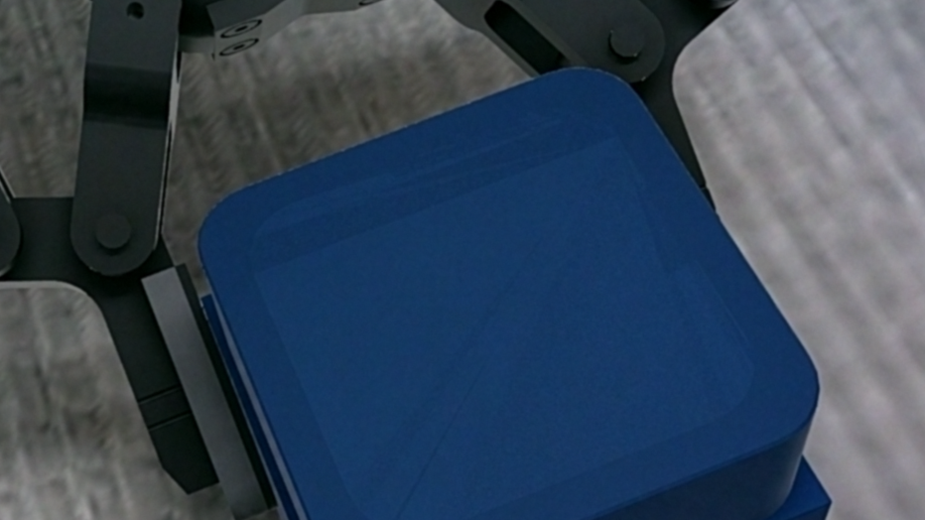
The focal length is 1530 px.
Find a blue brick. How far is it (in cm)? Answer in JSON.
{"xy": [609, 398], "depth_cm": 17.5}
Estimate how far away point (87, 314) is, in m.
0.272
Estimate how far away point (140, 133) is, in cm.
21.5
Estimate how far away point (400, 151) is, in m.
0.197
